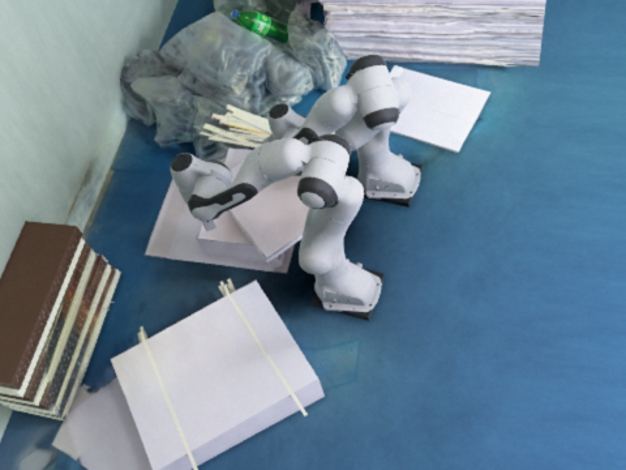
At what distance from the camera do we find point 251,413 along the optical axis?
2.44m

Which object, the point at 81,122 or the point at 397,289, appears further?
the point at 81,122

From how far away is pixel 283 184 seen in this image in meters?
2.83

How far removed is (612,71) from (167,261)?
1791mm

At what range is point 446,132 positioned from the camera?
299.4 cm

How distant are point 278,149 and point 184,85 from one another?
117.4cm

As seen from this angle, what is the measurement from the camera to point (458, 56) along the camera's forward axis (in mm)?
3132

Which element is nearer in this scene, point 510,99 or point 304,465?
point 304,465

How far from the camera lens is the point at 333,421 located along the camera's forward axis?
8.217 ft

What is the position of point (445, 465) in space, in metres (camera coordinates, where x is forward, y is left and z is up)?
(2.382, -0.388, -0.676)

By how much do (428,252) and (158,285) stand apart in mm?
961

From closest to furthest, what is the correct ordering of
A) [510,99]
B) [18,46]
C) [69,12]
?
[18,46] → [69,12] → [510,99]

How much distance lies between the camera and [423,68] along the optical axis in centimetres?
319.7

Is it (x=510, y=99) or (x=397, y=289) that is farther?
(x=510, y=99)

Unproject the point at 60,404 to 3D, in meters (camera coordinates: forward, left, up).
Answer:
(2.585, 0.821, -0.549)

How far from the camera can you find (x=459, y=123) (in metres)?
3.01

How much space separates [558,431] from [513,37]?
56.90 inches

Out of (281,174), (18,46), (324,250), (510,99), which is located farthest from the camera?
(510,99)

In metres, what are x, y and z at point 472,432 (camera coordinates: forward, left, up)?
(2.420, -0.475, -0.589)

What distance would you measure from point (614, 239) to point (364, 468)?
1108 mm

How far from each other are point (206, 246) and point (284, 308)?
0.36m

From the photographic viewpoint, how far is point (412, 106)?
10.127 ft

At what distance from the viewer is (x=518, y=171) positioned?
2.88 m
